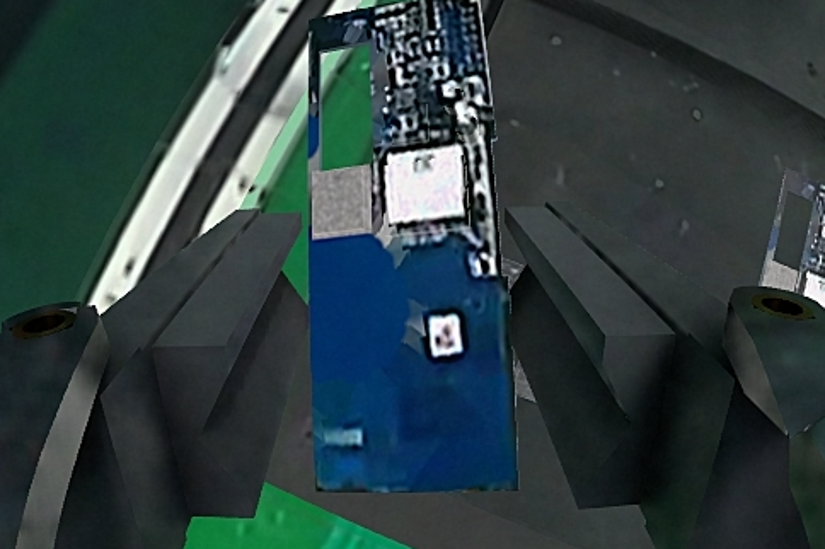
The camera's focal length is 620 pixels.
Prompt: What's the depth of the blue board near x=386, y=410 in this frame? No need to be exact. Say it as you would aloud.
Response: Eleven centimetres

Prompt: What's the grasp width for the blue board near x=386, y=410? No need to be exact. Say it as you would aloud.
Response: Four centimetres

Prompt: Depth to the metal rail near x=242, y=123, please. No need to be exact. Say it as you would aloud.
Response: Nineteen centimetres

